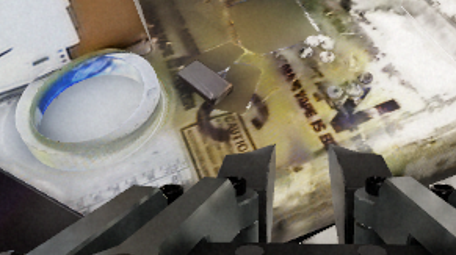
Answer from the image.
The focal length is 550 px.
Determine whether the tape roll is narrower than 4cm. Format: JSON
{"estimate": false}
From where this photo was taken, how far away is the tape roll in centimetres? Format: JSON
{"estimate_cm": 36.4}
